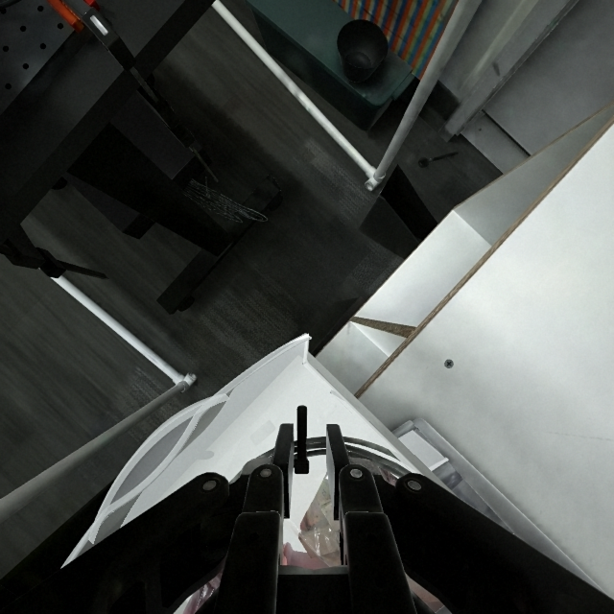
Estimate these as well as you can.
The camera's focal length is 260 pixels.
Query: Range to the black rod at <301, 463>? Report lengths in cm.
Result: 14
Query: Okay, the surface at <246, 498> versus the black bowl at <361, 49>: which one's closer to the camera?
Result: surface at <246, 498>
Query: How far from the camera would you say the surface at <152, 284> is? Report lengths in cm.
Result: 105
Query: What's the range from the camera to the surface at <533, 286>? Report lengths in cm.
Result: 21
